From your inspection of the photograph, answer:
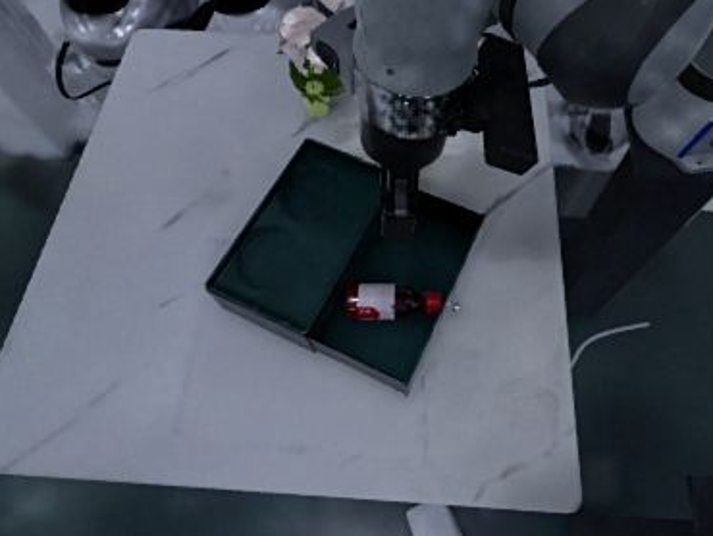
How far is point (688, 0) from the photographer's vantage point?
246 millimetres

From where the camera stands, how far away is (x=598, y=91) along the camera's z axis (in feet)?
0.941

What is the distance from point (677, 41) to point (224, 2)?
124.9 centimetres

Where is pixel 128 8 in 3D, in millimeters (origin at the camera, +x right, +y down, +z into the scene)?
(-557, -642, 1306)

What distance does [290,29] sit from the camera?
26.40 inches

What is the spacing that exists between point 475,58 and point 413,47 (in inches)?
2.47

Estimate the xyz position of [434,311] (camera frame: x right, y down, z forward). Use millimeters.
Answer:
(99, 52, 642)

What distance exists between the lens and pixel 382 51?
1.045 ft

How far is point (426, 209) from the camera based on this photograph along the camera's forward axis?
71.0cm

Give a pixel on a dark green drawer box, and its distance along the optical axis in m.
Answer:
(264, 270), 0.640 m

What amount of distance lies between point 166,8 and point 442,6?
1.316 meters

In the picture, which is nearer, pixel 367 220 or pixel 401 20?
pixel 401 20

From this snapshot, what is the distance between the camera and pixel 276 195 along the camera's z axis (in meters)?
0.682

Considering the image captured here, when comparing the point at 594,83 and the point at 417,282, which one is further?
the point at 417,282

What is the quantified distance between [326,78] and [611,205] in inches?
23.75

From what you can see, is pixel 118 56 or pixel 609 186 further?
pixel 118 56

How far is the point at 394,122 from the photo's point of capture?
36.7 cm

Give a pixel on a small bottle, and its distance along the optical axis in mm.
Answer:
(361,305), 637 mm

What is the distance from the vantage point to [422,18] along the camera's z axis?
0.925ft
